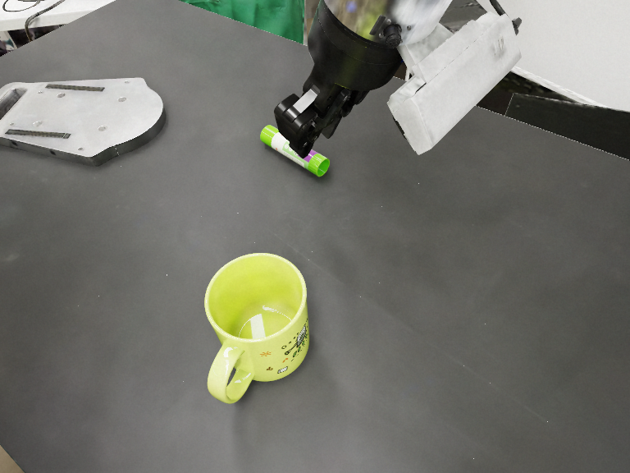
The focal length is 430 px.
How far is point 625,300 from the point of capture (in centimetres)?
45.7

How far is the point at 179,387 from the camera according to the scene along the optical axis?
1.358 ft

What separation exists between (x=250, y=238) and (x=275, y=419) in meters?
0.210

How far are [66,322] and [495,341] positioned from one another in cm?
44.4

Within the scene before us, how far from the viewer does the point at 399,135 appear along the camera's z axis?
626mm

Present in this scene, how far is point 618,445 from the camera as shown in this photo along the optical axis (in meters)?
0.374

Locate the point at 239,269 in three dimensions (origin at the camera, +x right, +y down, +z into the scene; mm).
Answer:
(-69, 30, 395)

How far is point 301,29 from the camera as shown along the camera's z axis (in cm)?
106.8

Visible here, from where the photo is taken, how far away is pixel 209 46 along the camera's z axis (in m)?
0.788

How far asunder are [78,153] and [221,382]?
0.421 m

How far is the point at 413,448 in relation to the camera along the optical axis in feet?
1.235

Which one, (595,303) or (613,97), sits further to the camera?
(613,97)

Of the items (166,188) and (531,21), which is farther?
(531,21)

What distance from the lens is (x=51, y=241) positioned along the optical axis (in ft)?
1.721

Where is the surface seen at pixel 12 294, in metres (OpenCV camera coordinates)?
(-0.336, 0.064, 0.481)

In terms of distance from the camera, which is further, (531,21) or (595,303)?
(531,21)

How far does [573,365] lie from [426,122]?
0.992 ft

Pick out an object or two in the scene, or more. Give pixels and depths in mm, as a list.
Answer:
- silver metal plate (79, 109): 651 mm
- yellow-green mug (269, 323): 443 mm
